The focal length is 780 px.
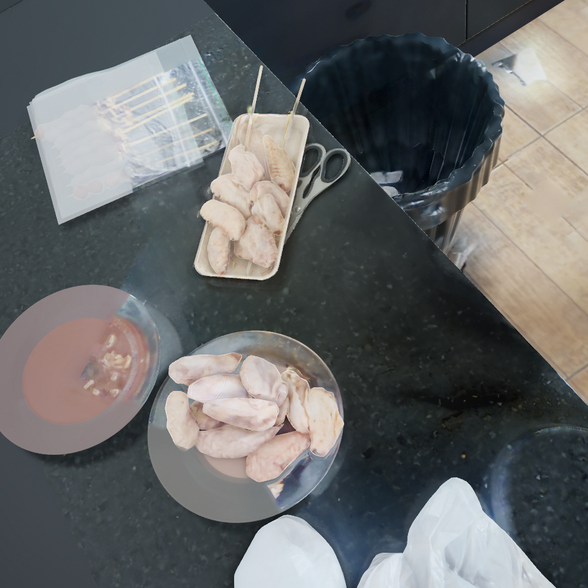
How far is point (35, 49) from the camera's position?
134.7 cm

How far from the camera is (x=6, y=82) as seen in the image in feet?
4.326

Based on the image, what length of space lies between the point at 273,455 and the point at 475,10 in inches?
66.73

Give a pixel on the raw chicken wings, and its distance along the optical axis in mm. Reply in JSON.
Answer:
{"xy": [228, 218], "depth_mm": 1040}

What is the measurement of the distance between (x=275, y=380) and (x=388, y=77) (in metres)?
1.164

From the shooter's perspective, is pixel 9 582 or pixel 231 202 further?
pixel 231 202

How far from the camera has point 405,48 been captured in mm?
1801

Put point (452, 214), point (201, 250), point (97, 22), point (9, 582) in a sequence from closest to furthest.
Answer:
point (9, 582)
point (201, 250)
point (97, 22)
point (452, 214)

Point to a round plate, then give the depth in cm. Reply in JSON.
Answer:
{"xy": [246, 498], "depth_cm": 86.9}

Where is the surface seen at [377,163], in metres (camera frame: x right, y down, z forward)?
(0.217, -0.339, 2.038)

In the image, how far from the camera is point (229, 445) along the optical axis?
0.910 metres

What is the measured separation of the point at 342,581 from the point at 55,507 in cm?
36.0

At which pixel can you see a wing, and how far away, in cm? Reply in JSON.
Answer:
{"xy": [325, 430], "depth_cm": 87.3}

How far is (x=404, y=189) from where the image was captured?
2043 millimetres

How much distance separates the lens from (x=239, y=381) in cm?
93.6

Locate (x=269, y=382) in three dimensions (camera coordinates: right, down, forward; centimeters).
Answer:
(-2.8, 10.4, 91.5)

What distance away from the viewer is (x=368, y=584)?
2.567 ft

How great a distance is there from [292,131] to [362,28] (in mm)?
961

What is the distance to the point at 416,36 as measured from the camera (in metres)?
1.785

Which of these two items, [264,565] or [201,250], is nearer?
[264,565]
